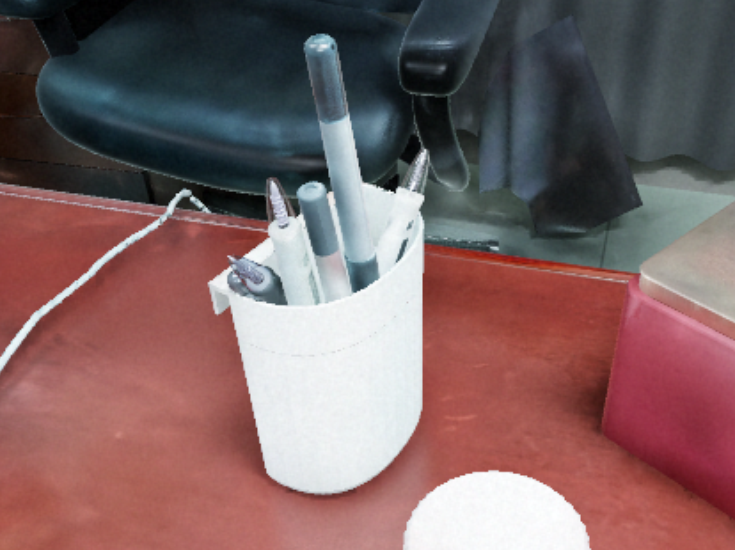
### Please tell me the depth of the surface at (309, 439) as seen from the camera. Tell me briefly.
Roughly 32.7 cm.

### What's the as-the-crow-flies distance from the pen at (327, 236) to the red box at (682, 385)? Tell me briefly.
~14.9 cm

### Next: depth of the surface at (75, 364) minus depth of the surface at (462, 465). Tell me briefly.
The gap is 6.8 cm.

### How far into the scene is the red box at (682, 385), counting from the camera? Tell me briefly.
Somewhere near 31.9 cm.

### Which is farther away in this picture, the surface at (370, 282) or the surface at (496, 233)? Tell me briefly.
The surface at (496, 233), I'd say.

### distance from camera to the pen at (327, 236)? Tell me briefly.
I'd say 27.9 cm.

### Distance of the surface at (707, 258) from the lens? Tell me briefly.
The depth is 32.4 cm.

### How far is the surface at (322, 203) from me, looking through this camera? Tell me briefly.
Roughly 27.0 cm from the viewpoint.

